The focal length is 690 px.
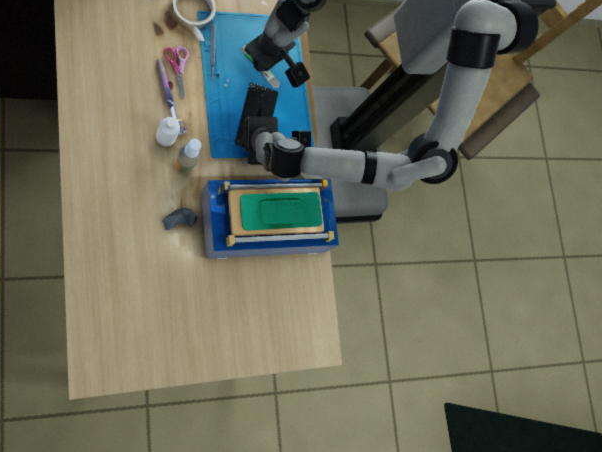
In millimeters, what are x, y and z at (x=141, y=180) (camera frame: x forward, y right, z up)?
(1479, -342, 98)

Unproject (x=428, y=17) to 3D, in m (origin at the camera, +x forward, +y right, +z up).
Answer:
(1.514, 0.280, 0.458)

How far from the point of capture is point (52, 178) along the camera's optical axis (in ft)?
7.39

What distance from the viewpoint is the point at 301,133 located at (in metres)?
1.49

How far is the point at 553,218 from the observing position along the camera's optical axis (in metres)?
2.85

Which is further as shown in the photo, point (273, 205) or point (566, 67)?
point (566, 67)

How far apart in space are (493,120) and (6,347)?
167.4 centimetres

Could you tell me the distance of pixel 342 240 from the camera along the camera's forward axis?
2.53m

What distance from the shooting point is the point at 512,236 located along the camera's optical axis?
2765 millimetres

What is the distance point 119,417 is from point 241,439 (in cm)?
39.6

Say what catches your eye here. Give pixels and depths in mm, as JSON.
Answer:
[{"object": "white bottle", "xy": [162, 136], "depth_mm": 1464}, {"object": "white masking tape roll", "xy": [183, 20], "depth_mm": 1575}, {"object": "pink scissors", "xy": [176, 73], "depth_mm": 1552}, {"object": "blue screen separator machine", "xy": [229, 217], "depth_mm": 1427}, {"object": "clear bottle", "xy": [188, 153], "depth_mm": 1420}]

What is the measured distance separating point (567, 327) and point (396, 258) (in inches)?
30.43

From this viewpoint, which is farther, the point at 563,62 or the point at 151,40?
the point at 563,62

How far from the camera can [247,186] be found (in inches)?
56.18

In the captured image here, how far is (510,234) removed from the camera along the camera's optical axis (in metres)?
2.76

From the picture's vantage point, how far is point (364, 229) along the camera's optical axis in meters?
2.56

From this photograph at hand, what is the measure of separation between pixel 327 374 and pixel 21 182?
1200 mm

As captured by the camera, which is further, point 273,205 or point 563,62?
point 563,62
